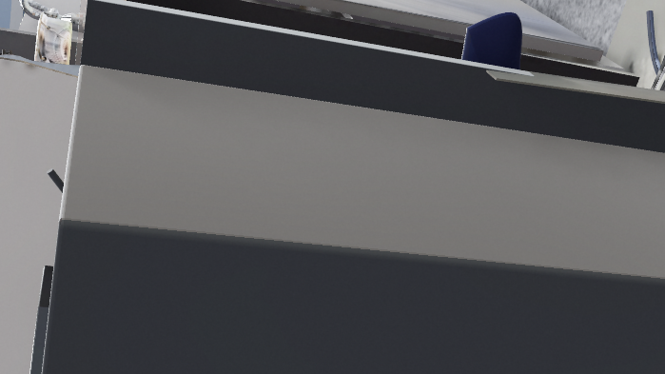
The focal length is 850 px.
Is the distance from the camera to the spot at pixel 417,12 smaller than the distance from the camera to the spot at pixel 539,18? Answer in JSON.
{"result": true}
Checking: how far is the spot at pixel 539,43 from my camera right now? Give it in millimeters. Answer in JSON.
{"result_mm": 833}
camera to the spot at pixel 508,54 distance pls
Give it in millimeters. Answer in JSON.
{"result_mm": 583}
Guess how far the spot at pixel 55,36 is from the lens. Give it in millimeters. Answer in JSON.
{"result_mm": 849}
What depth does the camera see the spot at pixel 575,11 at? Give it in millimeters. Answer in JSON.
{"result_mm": 965}
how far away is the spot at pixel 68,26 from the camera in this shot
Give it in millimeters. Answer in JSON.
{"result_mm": 865}
